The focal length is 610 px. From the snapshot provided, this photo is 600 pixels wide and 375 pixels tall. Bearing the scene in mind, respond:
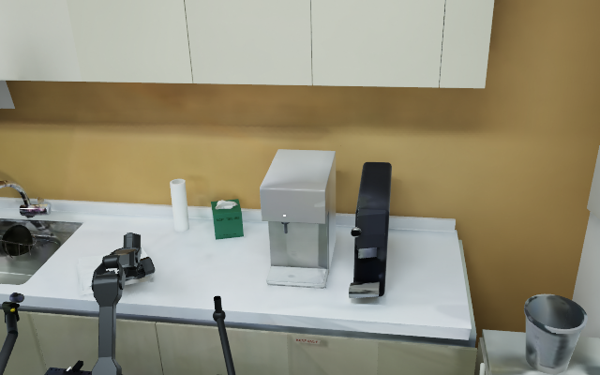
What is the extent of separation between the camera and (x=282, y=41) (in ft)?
6.309

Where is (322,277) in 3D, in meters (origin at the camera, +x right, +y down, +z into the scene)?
(0.077, 0.314, 2.140)

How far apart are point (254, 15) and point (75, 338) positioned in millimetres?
1309

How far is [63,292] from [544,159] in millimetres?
1808

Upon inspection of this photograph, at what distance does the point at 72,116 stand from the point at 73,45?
532 mm

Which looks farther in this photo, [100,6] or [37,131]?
[37,131]

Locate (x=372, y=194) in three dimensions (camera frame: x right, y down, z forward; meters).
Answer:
(0.240, 0.023, 2.020)

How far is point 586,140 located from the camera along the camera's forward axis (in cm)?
222.0

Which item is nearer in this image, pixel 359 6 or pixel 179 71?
pixel 359 6

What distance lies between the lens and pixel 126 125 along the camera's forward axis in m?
2.482

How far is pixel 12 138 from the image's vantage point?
259.2 cm

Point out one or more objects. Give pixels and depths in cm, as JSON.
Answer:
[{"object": "drip tray", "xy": [294, 276], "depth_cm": 215.3}, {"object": "black coffee machine", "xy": [379, 202], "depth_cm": 197.1}, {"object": "green tissue box", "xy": [223, 215], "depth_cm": 239.9}, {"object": "grey bin", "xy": [547, 341], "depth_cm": 191.1}, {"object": "white paper roll", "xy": [181, 212], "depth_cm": 246.6}]

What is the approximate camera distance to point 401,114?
2.285 m

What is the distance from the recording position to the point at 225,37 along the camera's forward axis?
1944 millimetres

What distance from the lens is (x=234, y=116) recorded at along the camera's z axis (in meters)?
2.392

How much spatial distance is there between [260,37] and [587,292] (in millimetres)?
1556

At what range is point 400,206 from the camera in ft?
8.046

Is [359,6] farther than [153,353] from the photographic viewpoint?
No
